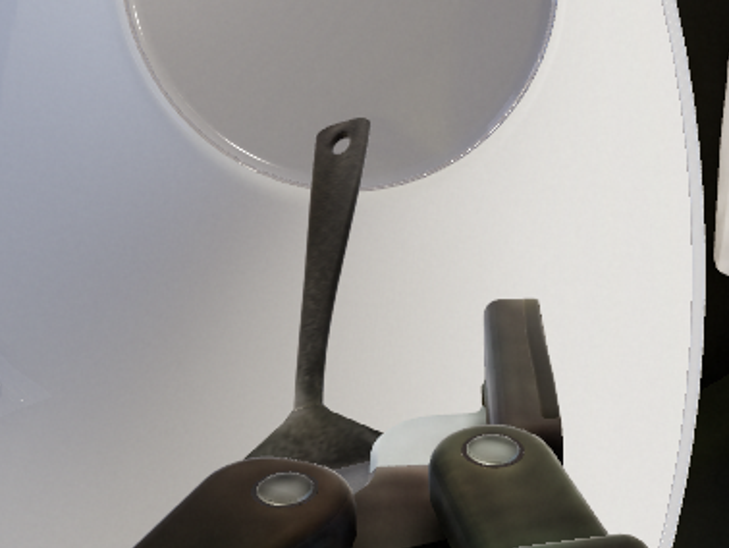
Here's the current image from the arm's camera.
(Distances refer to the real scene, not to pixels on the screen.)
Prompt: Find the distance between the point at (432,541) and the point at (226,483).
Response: 0.7 inches

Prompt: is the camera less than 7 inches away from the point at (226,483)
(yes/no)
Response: Yes

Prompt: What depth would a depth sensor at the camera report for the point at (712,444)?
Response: 17.3 inches

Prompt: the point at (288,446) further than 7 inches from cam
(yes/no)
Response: Yes

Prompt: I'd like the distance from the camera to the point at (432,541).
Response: 4.8 inches

